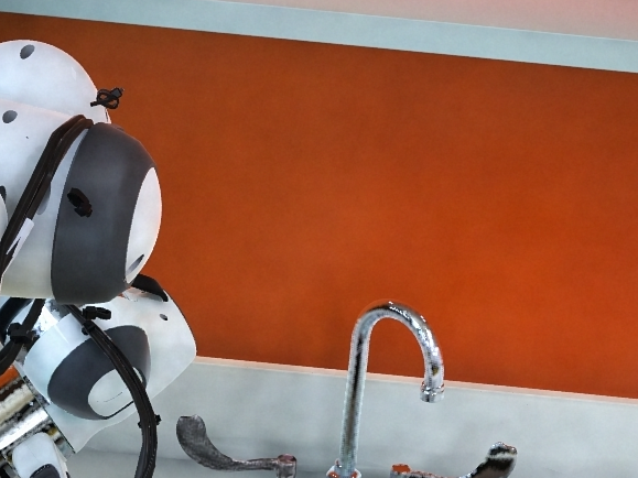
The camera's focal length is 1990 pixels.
[request] Any idea how far point [137, 98] is from point [99, 80]? [centimetres]
[reply] 4
[request] Order point [12, 149] and point [137, 98] by distance to the camera: which is closest?
[reply] point [12, 149]
[request] Say the depth of the faucet handle seen at [506, 458]. [centimetres]
[reply] 174
[request] Where along the depth axis is the faucet spout seen at [354, 405], counting from the camera? [centimetres]
[reply] 175
[request] What's the distance from my viewpoint to point [302, 284]? [centimetres]
[reply] 182
[request] Let me know the depth of point [369, 323]. [centimetres]
[reply] 171
[request] If I'm looking through this camera, how far away is point [222, 268]? [centimetres]
[reply] 182
[request] Along the viewing direction, how far away is point [323, 264]? [centimetres]
[reply] 181
